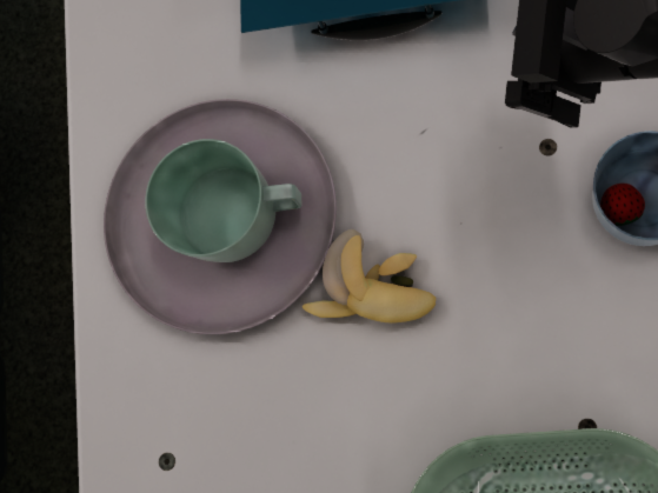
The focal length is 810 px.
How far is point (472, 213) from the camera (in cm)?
88.5
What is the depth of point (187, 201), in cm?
91.7
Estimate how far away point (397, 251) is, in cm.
88.8
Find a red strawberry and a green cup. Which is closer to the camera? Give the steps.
Red strawberry: pixel (618, 198), depth: about 82.3 cm
Green cup: pixel (212, 177), depth: about 92.0 cm
Comparison: 82.3 < 92.0
Closer: red strawberry
